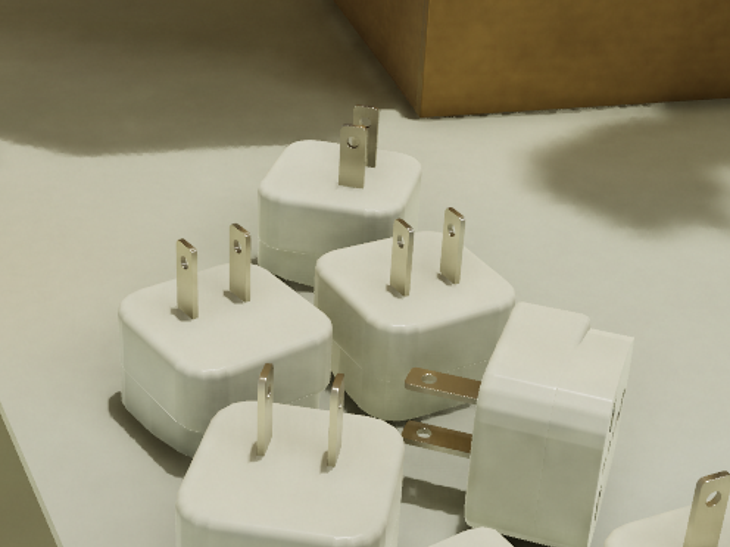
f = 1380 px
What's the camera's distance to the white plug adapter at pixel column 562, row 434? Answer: 24.2 cm
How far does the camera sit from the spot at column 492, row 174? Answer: 40.3 cm
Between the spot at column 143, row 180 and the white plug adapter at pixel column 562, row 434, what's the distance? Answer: 18.4 cm
